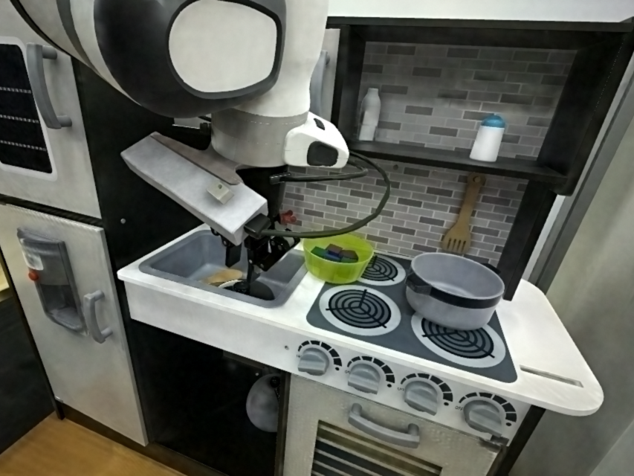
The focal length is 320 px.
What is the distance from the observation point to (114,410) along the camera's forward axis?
660 millimetres

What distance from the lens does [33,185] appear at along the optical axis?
1.590 ft

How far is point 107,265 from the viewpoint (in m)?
0.485

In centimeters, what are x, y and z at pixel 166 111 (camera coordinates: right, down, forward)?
(-8.9, -7.5, 18.5)

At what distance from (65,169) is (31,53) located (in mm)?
149

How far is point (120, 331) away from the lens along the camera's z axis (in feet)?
1.769

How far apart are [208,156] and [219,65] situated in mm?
109

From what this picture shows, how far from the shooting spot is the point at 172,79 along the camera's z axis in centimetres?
16.5

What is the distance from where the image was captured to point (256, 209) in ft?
0.761

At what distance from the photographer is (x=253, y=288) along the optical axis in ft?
1.866

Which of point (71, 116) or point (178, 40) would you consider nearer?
point (178, 40)

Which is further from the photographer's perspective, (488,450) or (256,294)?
(256,294)

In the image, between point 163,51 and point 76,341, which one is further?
point 76,341

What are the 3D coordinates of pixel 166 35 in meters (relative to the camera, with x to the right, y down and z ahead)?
(-0.073, -0.098, 0.151)

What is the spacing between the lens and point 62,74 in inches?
15.33

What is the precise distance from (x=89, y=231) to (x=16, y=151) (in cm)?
16.5

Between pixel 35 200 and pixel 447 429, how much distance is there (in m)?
0.701
